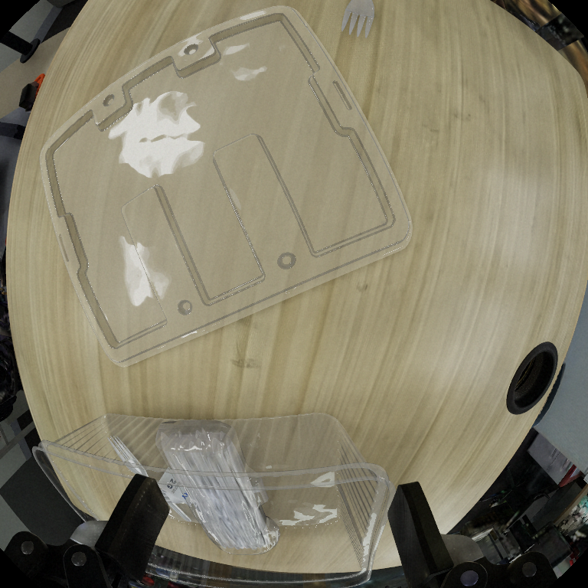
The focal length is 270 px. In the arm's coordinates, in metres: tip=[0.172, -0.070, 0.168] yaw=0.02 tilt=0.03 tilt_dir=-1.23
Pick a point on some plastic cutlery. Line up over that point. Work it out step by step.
Plastic cutlery: pixel (364, 8)
Going straight down, the gripper lands at: (283, 359)
Gap right in the image ≈ 0.069 m
Gap up in the image ≈ 0.301 m
Image right, in the arm's axes = (cos(yaw), sin(yaw)) = (cos(0.02), sin(0.02)) = (1.000, 0.020)
Image up, in the arm's axes = (-sin(yaw), cos(yaw)) = (-0.020, 1.000)
Move = gap right × image right + gap up × image up = 0.069 × (1.000, 0.020) + 0.301 × (-0.020, 1.000) = (0.063, 0.302) m
New position = tip + move = (0.172, -0.070) + (0.063, 0.302) = (0.235, 0.232) m
Length of the move = √(0.063² + 0.302²) = 0.309 m
Lined up to begin with (within 0.02 m)? 0.309 ≥ 0.02, so no
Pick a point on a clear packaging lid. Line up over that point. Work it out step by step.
Clear packaging lid: pixel (204, 115)
Going straight down, the gripper lands at: (283, 359)
Gap right in the image ≈ -0.055 m
Gap up in the image ≈ 0.183 m
Image right, in the arm's axes = (cos(yaw), sin(yaw)) = (cos(0.02), sin(0.02)) = (1.000, 0.020)
Image up, in the arm's axes = (-sin(yaw), cos(yaw)) = (-0.020, 1.000)
Move = gap right × image right + gap up × image up = -0.055 × (1.000, 0.020) + 0.183 × (-0.020, 1.000) = (-0.059, 0.182) m
New position = tip + move = (0.172, -0.070) + (-0.059, 0.182) = (0.113, 0.112) m
Length of the move = √((-0.059)² + 0.182²) = 0.191 m
Lined up to begin with (within 0.02 m)? 0.191 ≥ 0.02, so no
